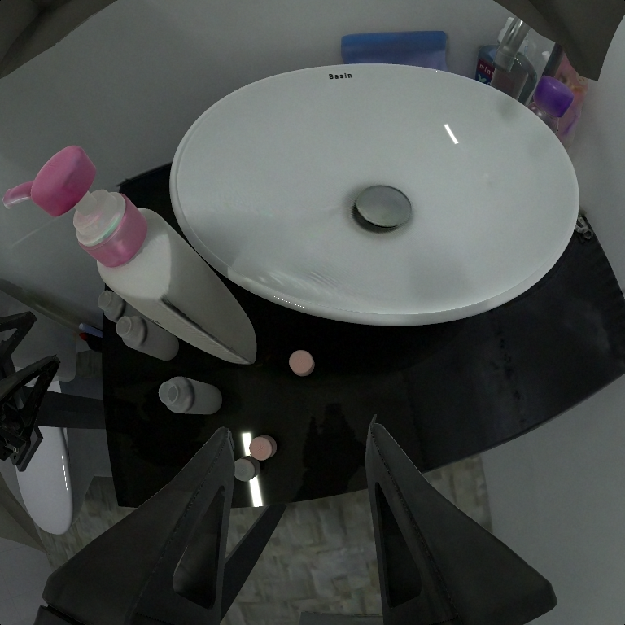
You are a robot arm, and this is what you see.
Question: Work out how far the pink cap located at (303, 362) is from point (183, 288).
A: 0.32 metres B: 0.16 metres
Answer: B

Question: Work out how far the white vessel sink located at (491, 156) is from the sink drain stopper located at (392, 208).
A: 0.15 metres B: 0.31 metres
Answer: A

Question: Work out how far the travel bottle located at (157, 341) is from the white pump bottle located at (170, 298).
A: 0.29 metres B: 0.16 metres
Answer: B

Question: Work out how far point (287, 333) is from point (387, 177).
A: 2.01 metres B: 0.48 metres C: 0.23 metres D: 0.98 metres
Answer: C

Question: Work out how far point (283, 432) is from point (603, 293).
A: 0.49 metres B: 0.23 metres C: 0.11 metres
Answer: A

